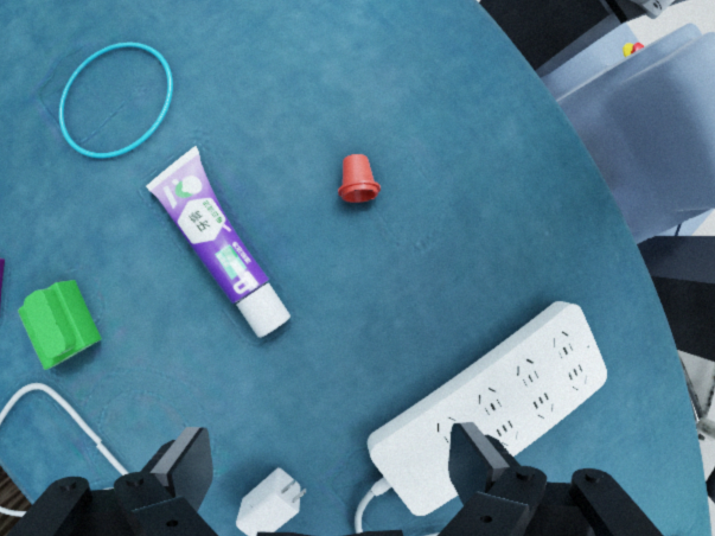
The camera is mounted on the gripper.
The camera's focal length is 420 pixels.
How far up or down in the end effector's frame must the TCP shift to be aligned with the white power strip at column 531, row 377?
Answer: It's 32 millimeters down.
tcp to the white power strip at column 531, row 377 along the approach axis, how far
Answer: The white power strip at column 531, row 377: 189 millimeters.
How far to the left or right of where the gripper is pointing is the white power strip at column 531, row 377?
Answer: I'd say 176 millimeters to the right.
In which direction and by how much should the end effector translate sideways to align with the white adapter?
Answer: Approximately 56 millimeters to the left.
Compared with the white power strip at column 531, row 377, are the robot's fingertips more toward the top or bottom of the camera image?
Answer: The robot's fingertips are closer to the bottom edge than the white power strip at column 531, row 377.
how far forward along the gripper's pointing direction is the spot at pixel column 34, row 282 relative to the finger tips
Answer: 201 millimeters ahead.
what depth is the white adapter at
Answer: Depth: 332 millimeters.
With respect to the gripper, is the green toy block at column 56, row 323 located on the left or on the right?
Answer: Left, that's it.
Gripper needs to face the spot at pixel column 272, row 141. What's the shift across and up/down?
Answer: 48 millimeters to the left and 164 millimeters up.
